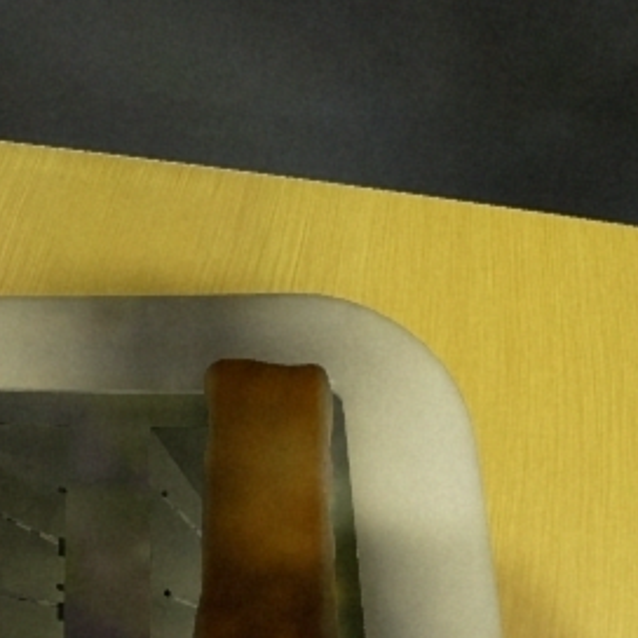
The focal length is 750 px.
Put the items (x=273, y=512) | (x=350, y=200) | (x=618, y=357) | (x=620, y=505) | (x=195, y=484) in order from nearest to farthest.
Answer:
(x=273, y=512) → (x=195, y=484) → (x=620, y=505) → (x=618, y=357) → (x=350, y=200)

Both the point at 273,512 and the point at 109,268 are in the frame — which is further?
the point at 109,268

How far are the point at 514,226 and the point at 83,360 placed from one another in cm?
25.2

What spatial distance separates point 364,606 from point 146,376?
53mm

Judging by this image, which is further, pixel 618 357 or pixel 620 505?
pixel 618 357

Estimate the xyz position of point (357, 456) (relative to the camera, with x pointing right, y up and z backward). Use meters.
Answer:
(0.006, -0.023, -0.122)

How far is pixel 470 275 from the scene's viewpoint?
32.4 centimetres

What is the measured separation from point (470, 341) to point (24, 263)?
0.661ft

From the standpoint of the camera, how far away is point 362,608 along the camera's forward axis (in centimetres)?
11.3

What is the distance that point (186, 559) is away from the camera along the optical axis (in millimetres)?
155

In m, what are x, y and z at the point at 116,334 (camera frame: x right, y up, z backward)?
(-0.036, -0.003, -0.130)

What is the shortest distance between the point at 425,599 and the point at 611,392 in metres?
0.217

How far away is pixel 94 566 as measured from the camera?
115 mm

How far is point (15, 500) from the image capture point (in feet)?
0.540

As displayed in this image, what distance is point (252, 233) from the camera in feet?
1.088

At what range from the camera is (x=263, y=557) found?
0.281ft

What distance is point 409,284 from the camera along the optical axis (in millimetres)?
322

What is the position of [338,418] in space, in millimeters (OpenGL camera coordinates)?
(3, -17, -127)

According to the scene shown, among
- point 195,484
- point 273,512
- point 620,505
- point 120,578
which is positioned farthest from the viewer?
point 620,505

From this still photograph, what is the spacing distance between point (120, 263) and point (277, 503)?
253mm

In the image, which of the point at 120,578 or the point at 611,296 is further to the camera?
the point at 611,296

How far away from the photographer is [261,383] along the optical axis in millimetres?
97

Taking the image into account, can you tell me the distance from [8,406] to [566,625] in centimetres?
22.6
